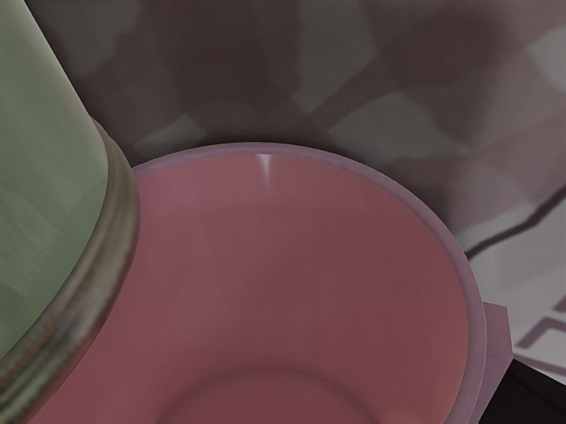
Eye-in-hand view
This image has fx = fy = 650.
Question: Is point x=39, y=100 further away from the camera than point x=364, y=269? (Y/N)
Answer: N.

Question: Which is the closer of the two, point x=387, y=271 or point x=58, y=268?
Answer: Point x=58, y=268.

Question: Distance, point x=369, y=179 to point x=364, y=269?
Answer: 0.8 inches.

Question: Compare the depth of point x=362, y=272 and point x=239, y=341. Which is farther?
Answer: Point x=239, y=341.

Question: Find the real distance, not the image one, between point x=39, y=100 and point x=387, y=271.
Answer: 2.4 inches.

